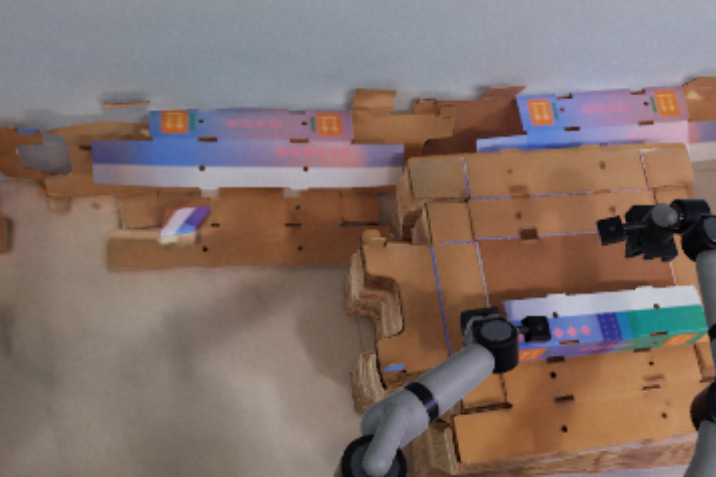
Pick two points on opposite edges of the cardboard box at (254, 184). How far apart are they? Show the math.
Physical size ≈ 33.8 cm
Endpoints: (246, 106), (263, 263)
Size in the image = √((263 - 246)² + (263 - 106)²) = 158 px
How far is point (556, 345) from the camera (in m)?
1.652
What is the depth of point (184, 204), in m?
1.953
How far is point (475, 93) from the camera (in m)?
1.967
